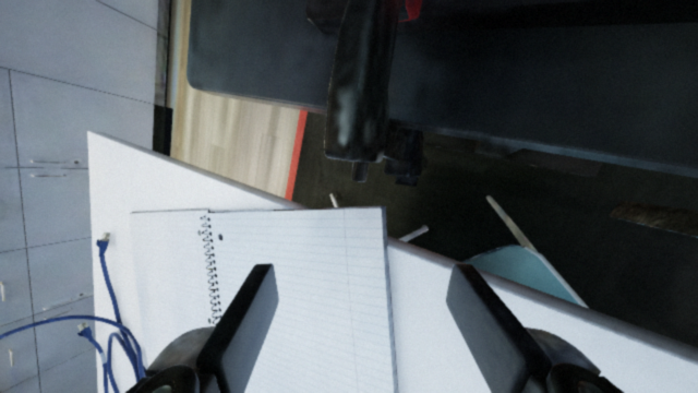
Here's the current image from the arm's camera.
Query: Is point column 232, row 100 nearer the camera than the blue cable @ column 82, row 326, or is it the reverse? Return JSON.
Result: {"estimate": "blue cable @ column 82, row 326"}
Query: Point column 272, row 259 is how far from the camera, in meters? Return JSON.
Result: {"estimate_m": 0.191}
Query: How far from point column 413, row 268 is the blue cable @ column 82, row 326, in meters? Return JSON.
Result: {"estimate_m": 0.727}
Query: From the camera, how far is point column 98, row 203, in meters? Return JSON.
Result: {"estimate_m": 0.392}
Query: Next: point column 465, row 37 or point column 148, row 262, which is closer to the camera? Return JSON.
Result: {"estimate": "point column 465, row 37"}
